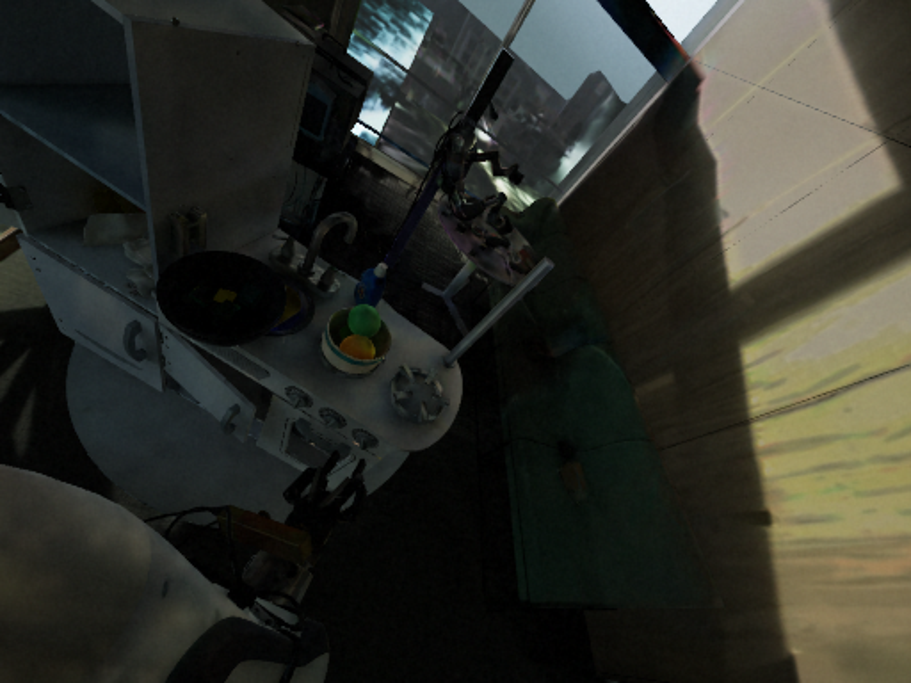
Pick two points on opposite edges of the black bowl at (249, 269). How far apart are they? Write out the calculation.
Actual span: about 15.3 cm
Opposite edges: (220, 251), (220, 339)
Span in pixels = 339 - 251 = 88 px
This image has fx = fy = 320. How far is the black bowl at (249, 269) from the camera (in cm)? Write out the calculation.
Depth = focal length * actual span / span in pixels = 320 * 15.3 / 88 = 55.6 cm
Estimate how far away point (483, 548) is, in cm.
182.7
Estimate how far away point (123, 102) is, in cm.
51.7
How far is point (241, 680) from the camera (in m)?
0.227
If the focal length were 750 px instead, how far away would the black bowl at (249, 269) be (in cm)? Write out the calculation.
Depth = focal length * actual span / span in pixels = 750 * 15.3 / 88 = 130.4 cm
